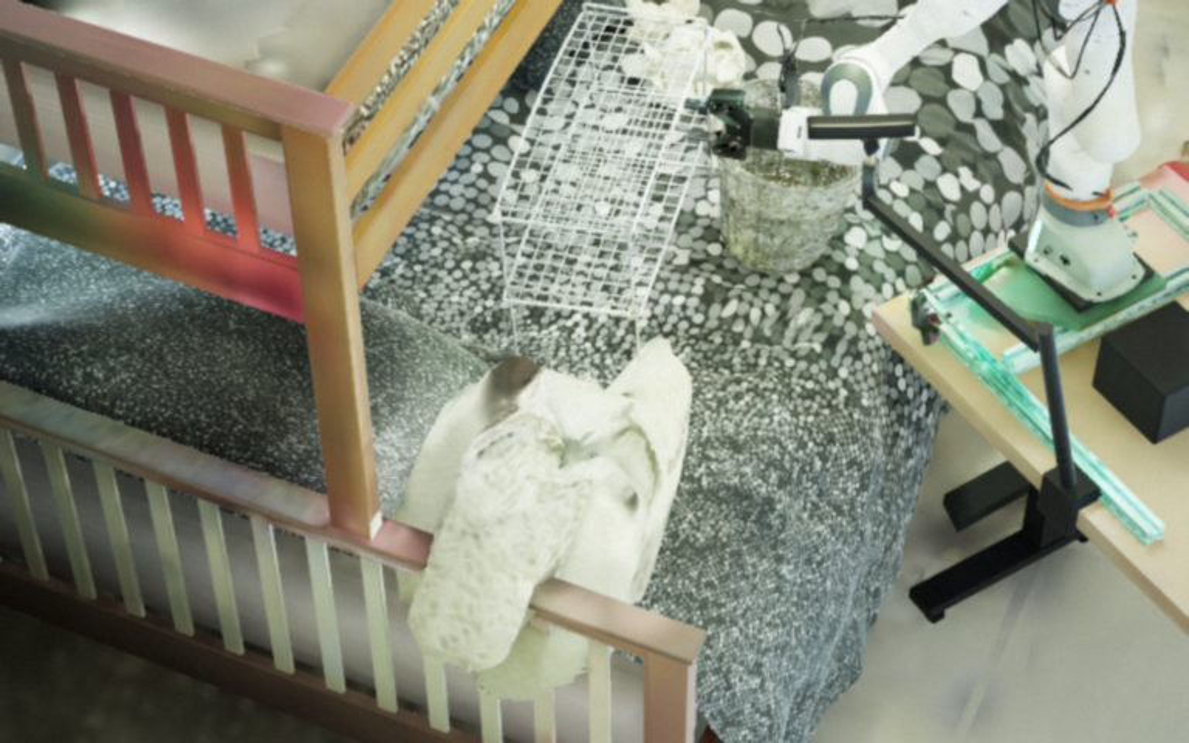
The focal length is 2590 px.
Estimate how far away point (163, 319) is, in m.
4.410
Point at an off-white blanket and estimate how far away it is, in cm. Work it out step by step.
Pixel: (556, 451)
Edges: (479, 690), (571, 376)
Size in pixels = √((571 - 479)² + (690 - 376)²) = 327 px
Physical size ≈ 54.2 cm
Depth = focal length · physical size / size in pixels = 2590 · 54.2 / 327 = 429.3 cm
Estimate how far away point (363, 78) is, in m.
3.545
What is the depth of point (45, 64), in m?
3.602
